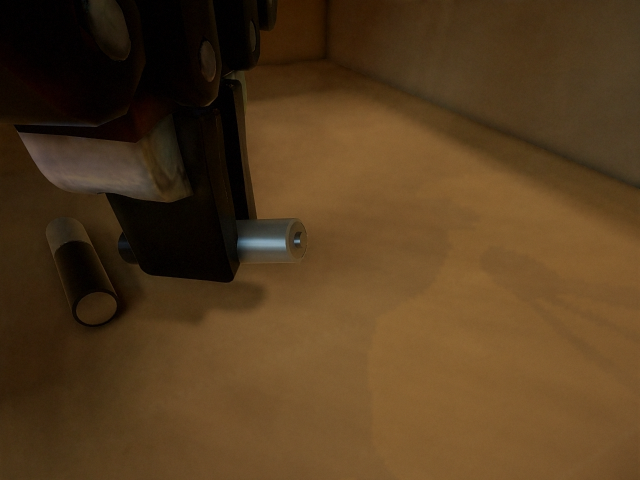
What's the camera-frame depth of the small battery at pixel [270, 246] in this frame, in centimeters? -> 7.1
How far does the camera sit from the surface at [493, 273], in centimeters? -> 10.5
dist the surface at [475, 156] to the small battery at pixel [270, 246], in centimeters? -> 14.2
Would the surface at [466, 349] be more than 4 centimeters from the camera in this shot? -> Yep.
